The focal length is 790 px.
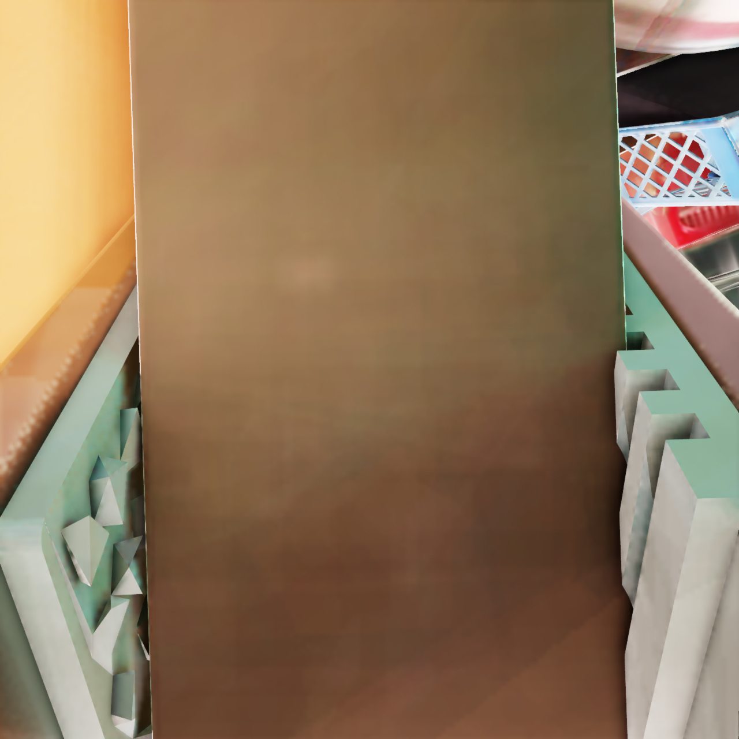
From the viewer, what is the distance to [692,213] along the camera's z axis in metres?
0.62

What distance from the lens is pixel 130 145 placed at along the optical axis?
8.0cm

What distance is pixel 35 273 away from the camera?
76mm

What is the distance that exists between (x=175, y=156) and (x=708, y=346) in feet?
0.10

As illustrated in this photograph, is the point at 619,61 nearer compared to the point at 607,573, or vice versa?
the point at 607,573

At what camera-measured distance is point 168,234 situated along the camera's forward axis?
0.143 ft

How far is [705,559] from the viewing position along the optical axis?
3.4 centimetres

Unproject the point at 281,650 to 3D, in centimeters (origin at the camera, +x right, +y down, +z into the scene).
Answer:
(-0.5, 1.5, 4.3)

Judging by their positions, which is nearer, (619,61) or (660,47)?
(660,47)

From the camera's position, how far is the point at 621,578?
0.141ft

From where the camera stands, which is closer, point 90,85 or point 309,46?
point 309,46

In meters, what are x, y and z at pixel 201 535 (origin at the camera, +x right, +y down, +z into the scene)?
(-0.009, 0.009, 0.043)

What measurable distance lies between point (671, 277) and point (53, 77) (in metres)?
0.06

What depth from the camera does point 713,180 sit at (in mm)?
511

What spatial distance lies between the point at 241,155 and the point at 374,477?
19 millimetres

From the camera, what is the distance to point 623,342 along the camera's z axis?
0.04 metres
